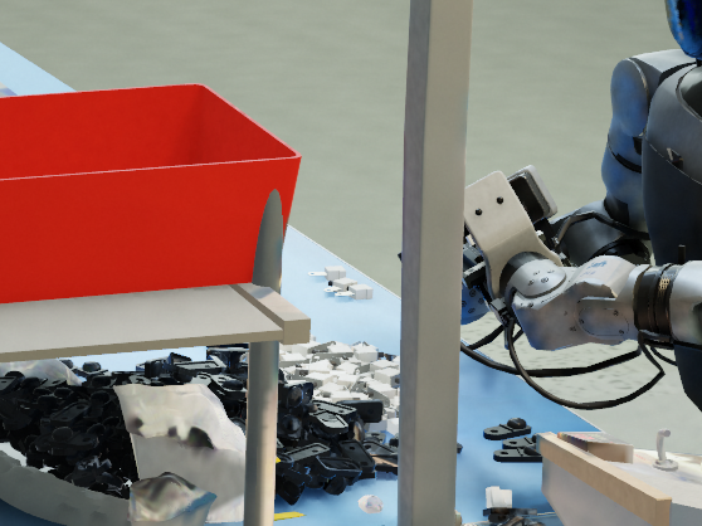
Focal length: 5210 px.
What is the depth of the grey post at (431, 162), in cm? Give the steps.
Actual size: about 4.9 cm
Opposite edges: (404, 162), (465, 164)
Size in the image = sqrt((465 - 404)^2 + (164 - 162)^2) = 61 px
Depth = focal length * actual size / size in the image = 5210 * 4.9 / 61 = 418.5 cm
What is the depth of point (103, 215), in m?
3.975
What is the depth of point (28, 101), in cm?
416.5
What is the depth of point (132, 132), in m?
4.201
